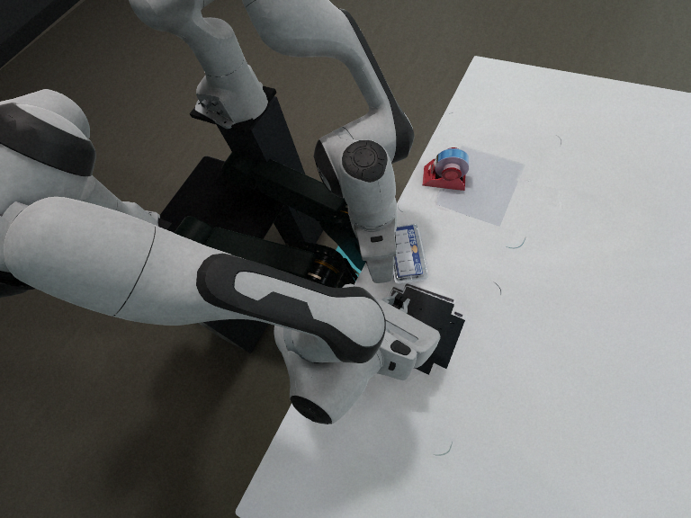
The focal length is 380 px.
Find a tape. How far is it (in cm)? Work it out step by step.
Pixel: (447, 160)
Endpoints: (425, 165), (468, 170)
Size in the image = √((468 − 425)² + (170 − 165)²) = 43 px
Actual size ≈ 10.4 cm
Depth = focal length × actual size / size in the image = 380 × 10.4 / 43 = 91.9 cm
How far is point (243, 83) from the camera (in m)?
1.011
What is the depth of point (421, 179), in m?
0.914
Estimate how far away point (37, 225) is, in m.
0.348
